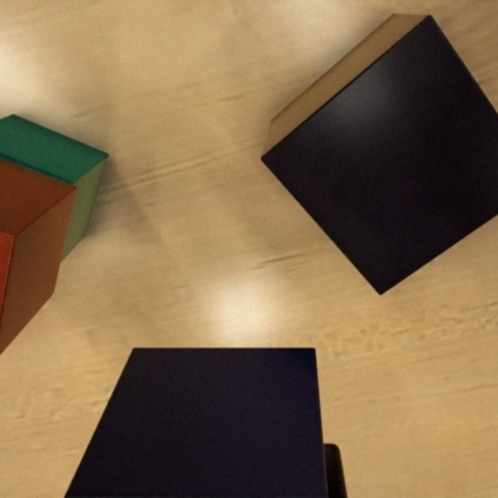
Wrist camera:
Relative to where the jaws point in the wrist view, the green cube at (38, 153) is 5.6 centimetres up.
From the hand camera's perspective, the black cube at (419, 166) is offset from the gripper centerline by 6.1 centimetres up.
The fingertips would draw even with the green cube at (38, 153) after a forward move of 10.7 centimetres.
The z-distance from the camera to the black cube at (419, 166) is 17.6 centimetres.
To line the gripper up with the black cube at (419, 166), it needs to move 6.0 centimetres to the right.
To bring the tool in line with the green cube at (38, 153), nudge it left.
